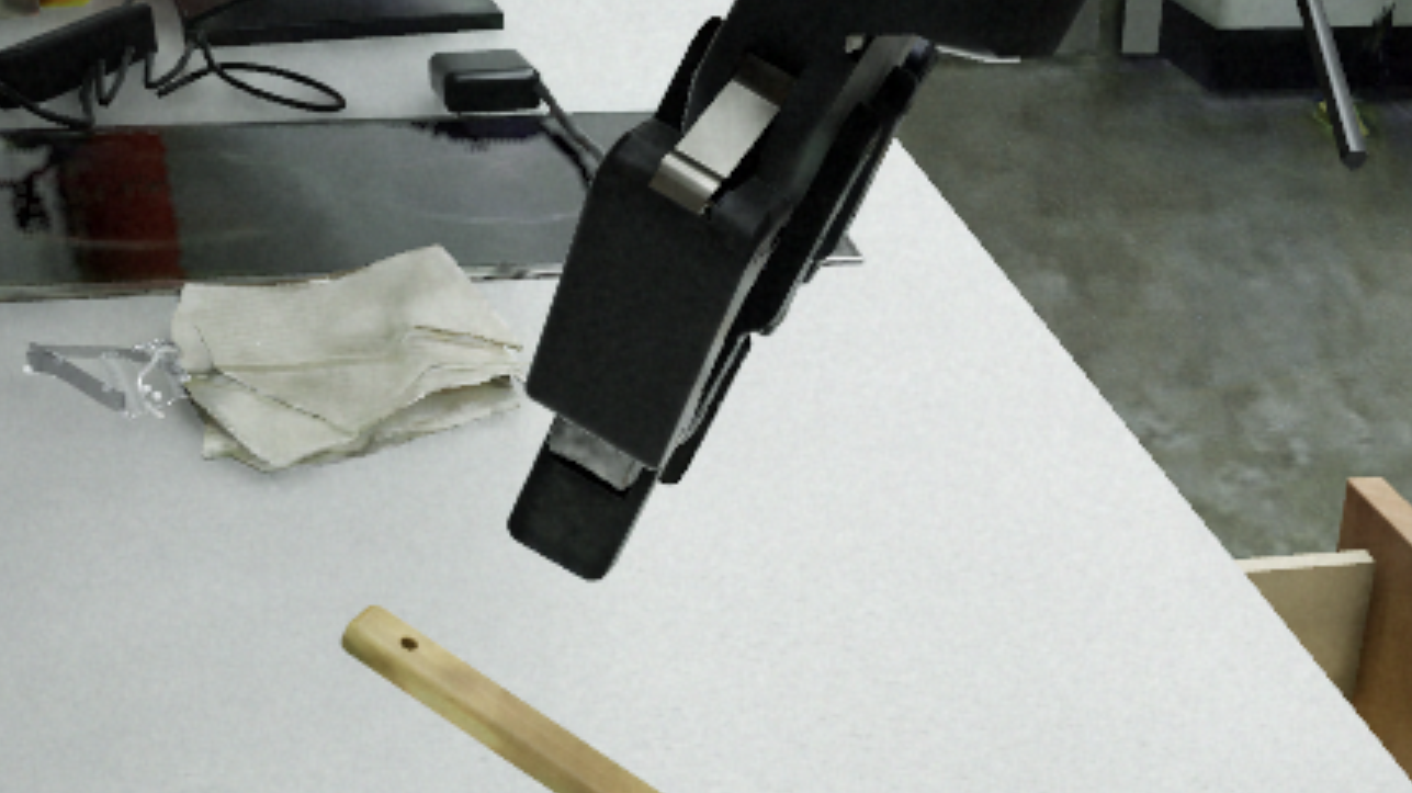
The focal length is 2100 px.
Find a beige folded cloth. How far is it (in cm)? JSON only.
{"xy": [429, 330], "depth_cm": 98.5}
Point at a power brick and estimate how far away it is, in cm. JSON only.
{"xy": [37, 64], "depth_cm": 133.5}
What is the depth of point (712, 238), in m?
0.317
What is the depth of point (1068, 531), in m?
0.863
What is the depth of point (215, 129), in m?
1.299
